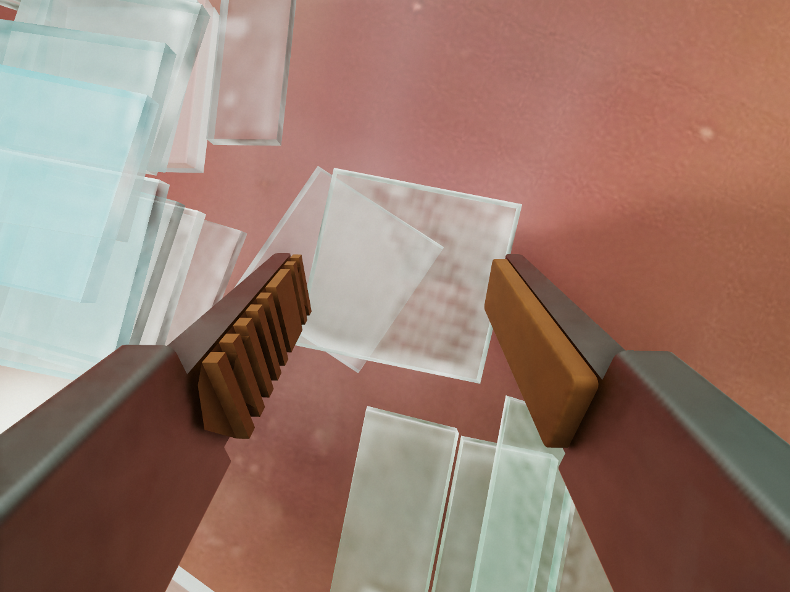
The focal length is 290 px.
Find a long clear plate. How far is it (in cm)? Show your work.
Location: (390, 457)
Edges: (348, 498), (442, 517)
Apparent span = √((442 - 348)² + (517 - 498)²) = 96 px
Actual span ≈ 3.0 cm
Distance from the camera = focal length × actual span / apparent span = 290 × 3.0 / 96 = 9.1 cm
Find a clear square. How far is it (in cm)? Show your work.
Location: (424, 307)
Edges: (389, 364), (427, 185)
Apparent span = √((427 - 389)² + (364 - 185)²) = 183 px
Actual span ≈ 4.8 cm
Distance from the camera = focal length × actual span / apparent span = 290 × 4.8 / 183 = 7.6 cm
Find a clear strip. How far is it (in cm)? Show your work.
Location: (252, 100)
Edges: (213, 68), (288, 75)
Apparent span = √((288 - 213)² + (75 - 68)²) = 75 px
Actual span ≈ 2.4 cm
Distance from the camera = focal length × actual span / apparent span = 290 × 2.4 / 75 = 9.3 cm
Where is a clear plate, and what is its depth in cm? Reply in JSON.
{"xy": [155, 271], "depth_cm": 8.8}
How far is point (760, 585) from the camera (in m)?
0.020
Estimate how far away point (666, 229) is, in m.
0.098
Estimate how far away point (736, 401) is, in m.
0.096
